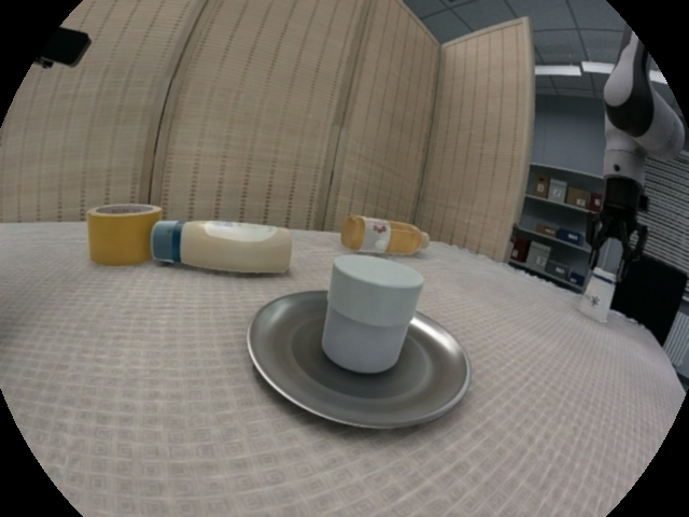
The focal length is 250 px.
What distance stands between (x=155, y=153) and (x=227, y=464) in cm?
59.1

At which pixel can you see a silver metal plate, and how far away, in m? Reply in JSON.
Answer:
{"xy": [272, 330], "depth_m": 0.151}

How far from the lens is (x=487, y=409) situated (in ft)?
0.36

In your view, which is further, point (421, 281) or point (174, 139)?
point (174, 139)

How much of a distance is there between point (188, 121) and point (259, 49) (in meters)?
0.25

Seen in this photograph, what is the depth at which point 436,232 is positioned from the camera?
954 millimetres

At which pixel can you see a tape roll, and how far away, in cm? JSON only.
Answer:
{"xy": [122, 226], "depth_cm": 17.8}

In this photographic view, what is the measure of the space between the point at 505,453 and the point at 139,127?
0.70m

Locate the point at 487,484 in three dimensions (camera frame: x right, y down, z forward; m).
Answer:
(0.059, 0.093, 0.063)

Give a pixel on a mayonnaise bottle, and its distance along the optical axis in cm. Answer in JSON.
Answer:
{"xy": [223, 240], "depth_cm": 21.7}

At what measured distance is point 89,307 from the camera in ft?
0.37

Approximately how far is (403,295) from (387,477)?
0.08m

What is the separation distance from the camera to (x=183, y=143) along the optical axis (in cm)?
44.5

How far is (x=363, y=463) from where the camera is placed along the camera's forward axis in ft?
0.25

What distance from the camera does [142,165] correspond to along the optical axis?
15.81 inches

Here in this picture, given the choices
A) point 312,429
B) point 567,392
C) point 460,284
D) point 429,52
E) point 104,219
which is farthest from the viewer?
point 429,52

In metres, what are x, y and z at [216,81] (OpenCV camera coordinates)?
(-0.293, -0.407, 0.431)

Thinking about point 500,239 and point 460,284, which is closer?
point 460,284

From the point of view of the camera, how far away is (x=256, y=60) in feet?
1.51

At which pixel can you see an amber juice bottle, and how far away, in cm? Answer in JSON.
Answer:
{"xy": [364, 231], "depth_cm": 40.9}

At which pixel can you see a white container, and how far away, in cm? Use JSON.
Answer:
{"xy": [600, 283], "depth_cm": 27.2}

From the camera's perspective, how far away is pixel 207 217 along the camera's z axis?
20.97 inches
